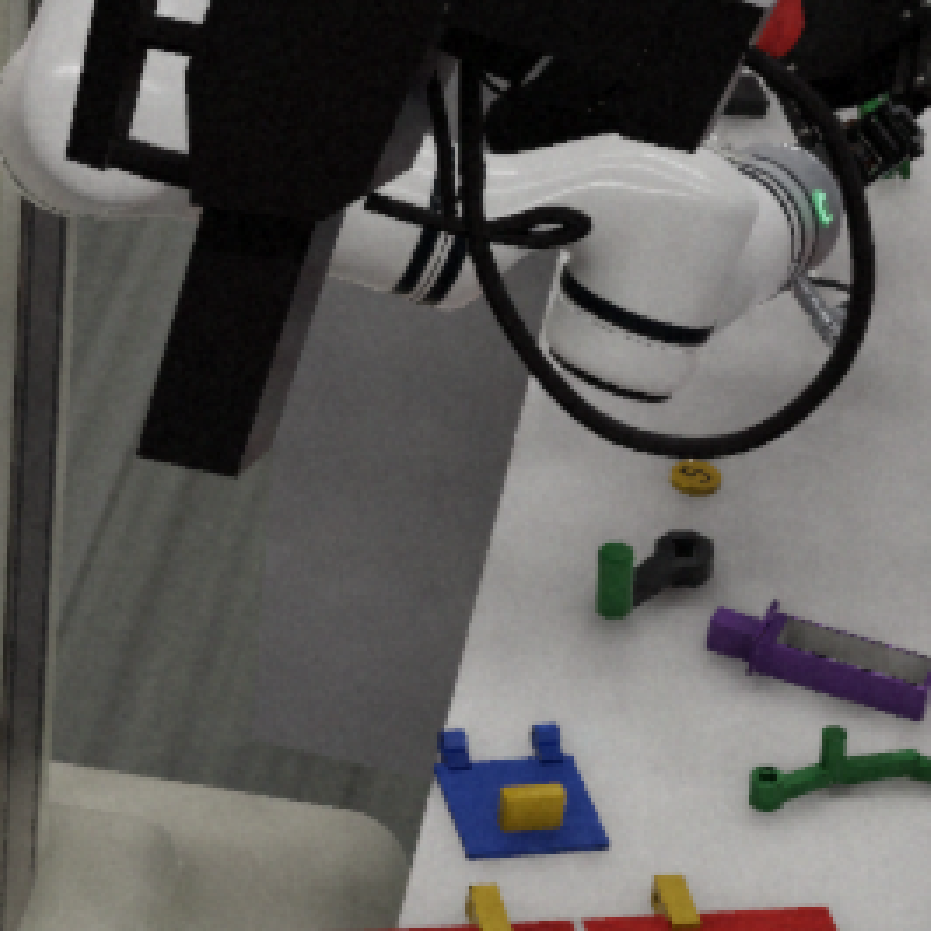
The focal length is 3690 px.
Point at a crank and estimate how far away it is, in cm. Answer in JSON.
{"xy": [614, 600], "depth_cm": 163.1}
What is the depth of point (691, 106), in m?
0.77
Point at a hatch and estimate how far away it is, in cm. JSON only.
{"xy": [519, 827], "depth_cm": 150.1}
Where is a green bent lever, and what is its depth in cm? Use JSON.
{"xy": [771, 796], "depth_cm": 152.4}
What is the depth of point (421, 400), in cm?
256.3
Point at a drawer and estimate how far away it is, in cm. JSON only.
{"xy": [894, 680], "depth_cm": 158.4}
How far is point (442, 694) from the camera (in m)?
2.69
